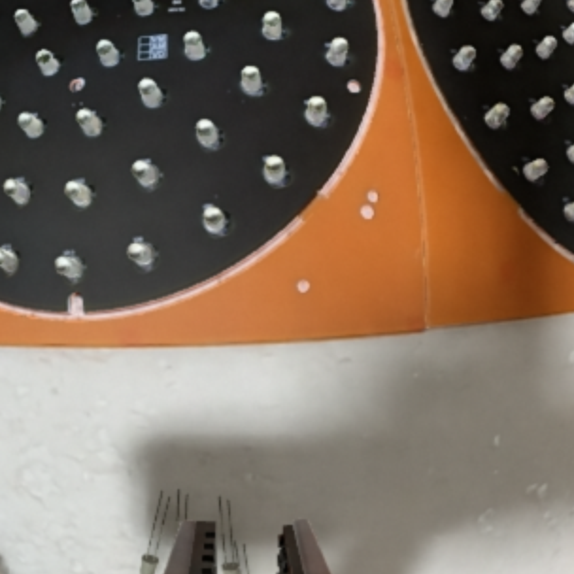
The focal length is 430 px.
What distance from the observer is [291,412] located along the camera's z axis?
12.1cm

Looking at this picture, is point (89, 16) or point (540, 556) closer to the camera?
point (89, 16)

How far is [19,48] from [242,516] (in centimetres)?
16.6

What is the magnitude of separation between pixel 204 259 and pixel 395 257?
5.3 centimetres

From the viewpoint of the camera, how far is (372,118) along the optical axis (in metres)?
0.120

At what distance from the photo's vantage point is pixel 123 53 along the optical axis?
11.0 cm

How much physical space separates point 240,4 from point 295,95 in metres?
0.036

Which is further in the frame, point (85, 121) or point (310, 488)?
point (310, 488)

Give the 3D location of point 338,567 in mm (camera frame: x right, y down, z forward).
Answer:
(20, 94, 125)

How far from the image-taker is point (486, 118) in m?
0.122

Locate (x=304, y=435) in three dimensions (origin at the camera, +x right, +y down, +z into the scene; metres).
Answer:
(0.006, 0.043, 0.122)

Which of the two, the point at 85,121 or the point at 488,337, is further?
the point at 488,337

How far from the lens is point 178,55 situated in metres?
0.112

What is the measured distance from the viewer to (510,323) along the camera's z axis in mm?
128

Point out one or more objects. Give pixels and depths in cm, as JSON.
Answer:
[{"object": "black board", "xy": [184, 118], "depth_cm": 11.3}]

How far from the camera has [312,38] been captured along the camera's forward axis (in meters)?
0.116

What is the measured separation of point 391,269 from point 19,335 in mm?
109

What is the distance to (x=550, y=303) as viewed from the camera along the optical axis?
0.127 m
